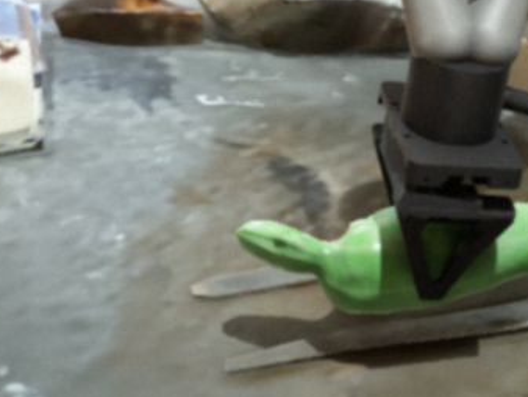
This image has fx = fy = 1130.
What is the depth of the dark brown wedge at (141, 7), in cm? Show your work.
Actual size ≈ 15.0 cm
Edges: (65, 2), (201, 11)
Apparent size = √((201 − 65)² + (11 − 2)²) = 136 px
Distance from the camera = focal length × actual size / apparent size = 1130 × 15.0 / 136 = 124.6 cm
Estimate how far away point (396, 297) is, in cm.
65.3
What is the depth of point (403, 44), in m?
1.125
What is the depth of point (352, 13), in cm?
107.5
